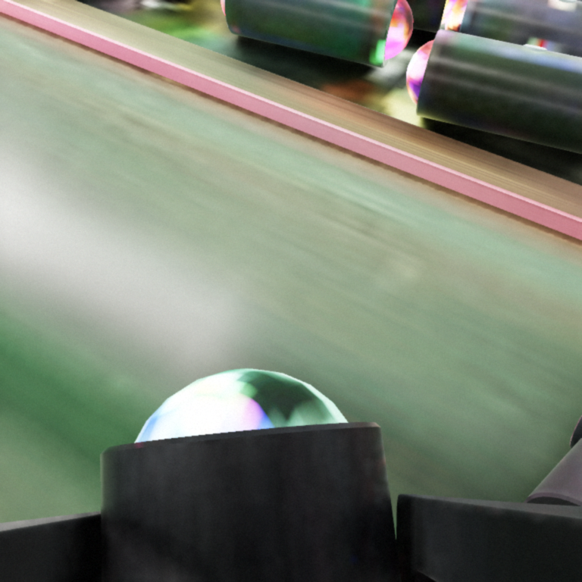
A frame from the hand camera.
how should the end effector move to reach the dark grey light @ <517, 84>, relative to itself
Use cm. Roughly is fine. Return JSON. Positive means right and down and forward.
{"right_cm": 11, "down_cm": -13, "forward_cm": 20}
